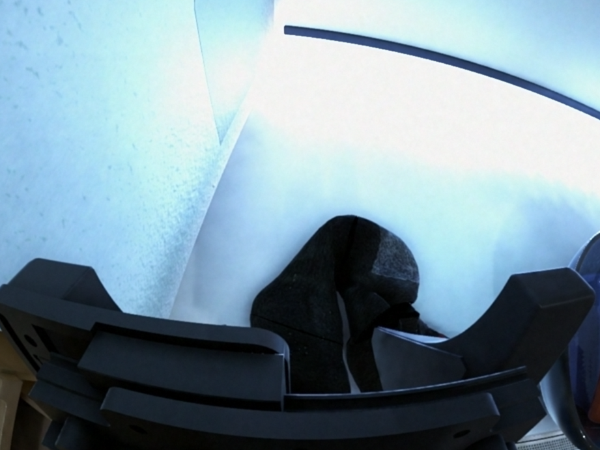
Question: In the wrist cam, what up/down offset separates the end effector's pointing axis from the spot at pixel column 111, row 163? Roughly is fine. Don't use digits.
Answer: nine centimetres up

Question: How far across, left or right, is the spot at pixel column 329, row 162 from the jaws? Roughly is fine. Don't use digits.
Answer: two centimetres to the right

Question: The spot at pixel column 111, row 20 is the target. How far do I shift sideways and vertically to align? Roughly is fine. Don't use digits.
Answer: seven centimetres to the left, fifteen centimetres up

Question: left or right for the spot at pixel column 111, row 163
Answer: left

